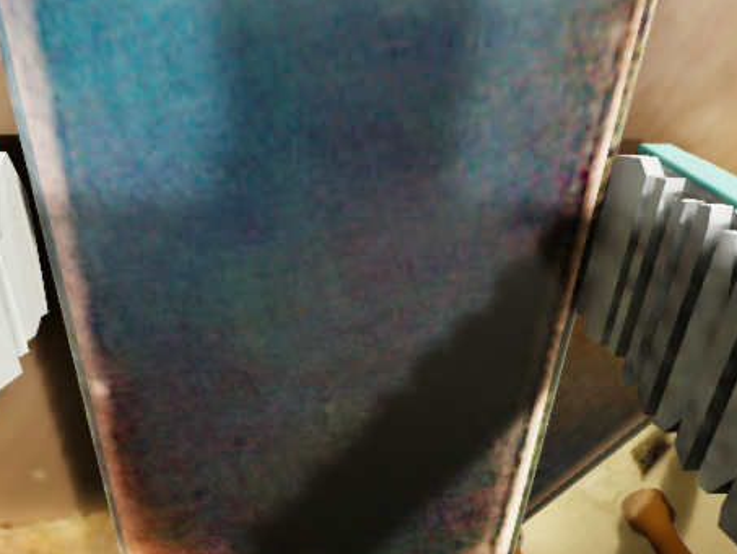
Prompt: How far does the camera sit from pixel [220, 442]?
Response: Looks like 9 centimetres.

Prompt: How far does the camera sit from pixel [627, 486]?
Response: Looks like 123 centimetres.

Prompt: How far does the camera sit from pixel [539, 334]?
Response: Looks like 9 centimetres.

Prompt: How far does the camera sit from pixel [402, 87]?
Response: Looks like 7 centimetres.

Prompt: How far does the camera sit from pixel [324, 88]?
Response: Looks like 7 centimetres.

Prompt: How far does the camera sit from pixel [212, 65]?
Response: Looks like 7 centimetres.

